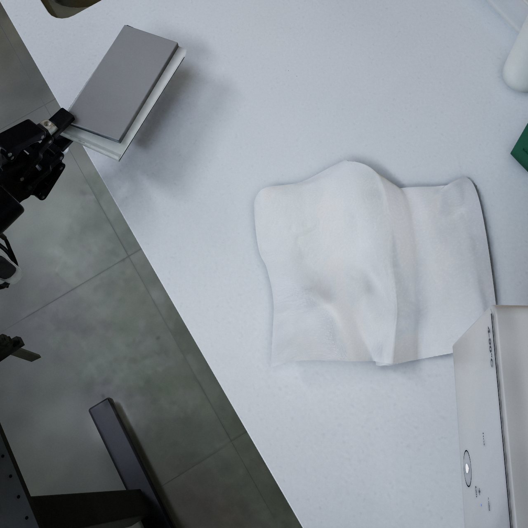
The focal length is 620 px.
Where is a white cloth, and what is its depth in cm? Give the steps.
Position in the image: (370, 272)
Edge pixels: (268, 274), (488, 249)
Size in the image = sqrt((488 - 268)^2 + (274 - 249)^2) = 221 px
Physical size ≈ 26.8 cm
Distance from the camera = focal length * physical size / size in the image = 620 * 26.8 / 221 = 75.2 cm
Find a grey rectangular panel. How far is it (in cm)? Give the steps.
Position in the image: (138, 62)
Edge pixels: (86, 146), (156, 35)
Size in the image = sqrt((156 - 86)^2 + (146 - 35)^2) = 131 px
Physical size ≈ 17.5 cm
Distance from the camera = focal length * physical size / size in the image = 620 * 17.5 / 131 = 82.8 cm
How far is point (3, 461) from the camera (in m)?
0.81
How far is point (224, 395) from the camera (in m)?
1.58
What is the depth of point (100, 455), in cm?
156.4
